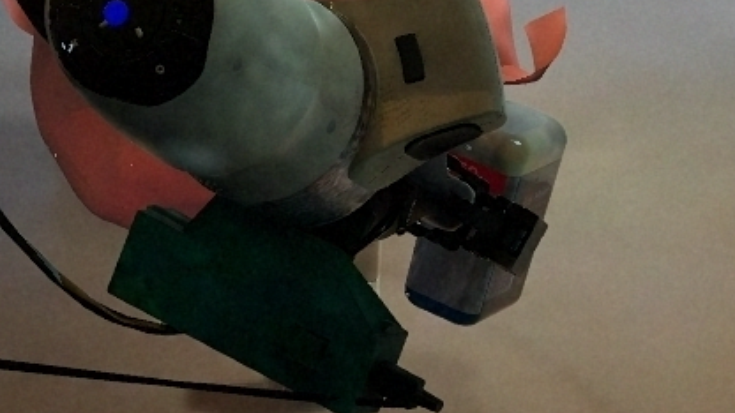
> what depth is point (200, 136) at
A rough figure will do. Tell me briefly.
Estimated at 6 feet.
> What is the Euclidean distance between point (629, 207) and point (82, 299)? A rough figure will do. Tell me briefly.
approx 2 feet
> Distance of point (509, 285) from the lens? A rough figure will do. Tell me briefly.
It's roughly 7 feet from the lens.
